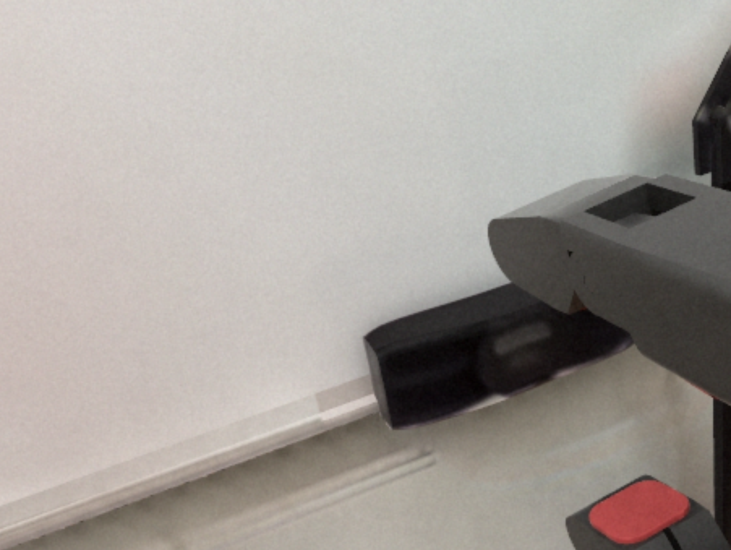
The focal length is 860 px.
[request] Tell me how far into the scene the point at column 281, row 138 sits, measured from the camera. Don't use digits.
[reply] Thirty-eight centimetres.
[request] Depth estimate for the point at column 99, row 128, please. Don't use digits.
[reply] Thirty-six centimetres.
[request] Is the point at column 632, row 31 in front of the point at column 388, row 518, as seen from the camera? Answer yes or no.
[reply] Yes.
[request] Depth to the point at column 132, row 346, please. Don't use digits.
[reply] Thirty-nine centimetres.
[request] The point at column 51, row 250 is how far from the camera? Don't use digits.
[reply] Thirty-seven centimetres.
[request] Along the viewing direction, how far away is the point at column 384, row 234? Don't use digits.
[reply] Forty-two centimetres.
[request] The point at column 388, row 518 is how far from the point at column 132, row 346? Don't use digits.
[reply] Twenty centimetres.
